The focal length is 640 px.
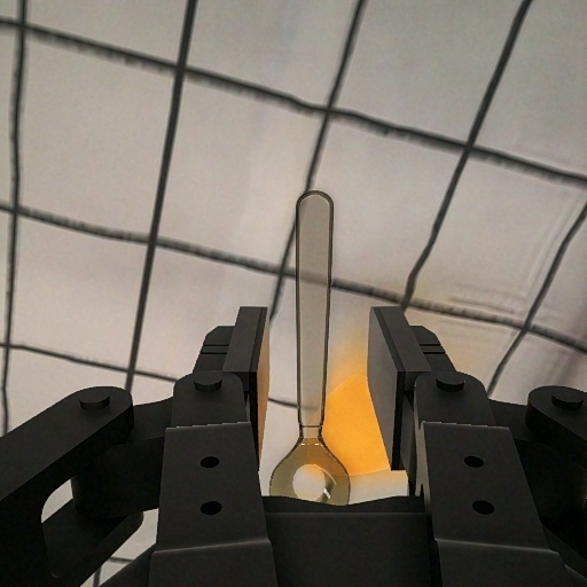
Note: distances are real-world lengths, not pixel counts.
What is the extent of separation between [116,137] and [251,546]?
0.13 meters

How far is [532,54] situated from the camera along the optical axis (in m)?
0.15

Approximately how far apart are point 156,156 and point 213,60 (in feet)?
0.10

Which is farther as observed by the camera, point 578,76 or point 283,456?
point 283,456

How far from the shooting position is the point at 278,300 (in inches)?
7.47

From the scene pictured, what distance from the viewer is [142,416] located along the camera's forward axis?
111mm

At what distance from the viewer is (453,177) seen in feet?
0.56

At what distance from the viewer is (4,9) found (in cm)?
14.9

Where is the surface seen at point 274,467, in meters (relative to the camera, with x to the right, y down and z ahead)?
(-0.007, 0.061, 0.224)

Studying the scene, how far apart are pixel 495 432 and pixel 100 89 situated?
0.12 m

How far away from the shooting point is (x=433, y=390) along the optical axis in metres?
0.11

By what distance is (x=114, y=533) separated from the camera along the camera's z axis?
0.11 metres

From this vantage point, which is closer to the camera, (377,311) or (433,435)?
(433,435)

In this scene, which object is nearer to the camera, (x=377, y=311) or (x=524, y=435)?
(x=524, y=435)

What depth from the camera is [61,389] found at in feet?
0.68

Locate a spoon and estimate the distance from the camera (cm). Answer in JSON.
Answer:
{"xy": [318, 226], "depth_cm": 17.5}

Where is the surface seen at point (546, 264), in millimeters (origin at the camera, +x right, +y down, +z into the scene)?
(73, -8, 184)

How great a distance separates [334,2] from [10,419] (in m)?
0.17
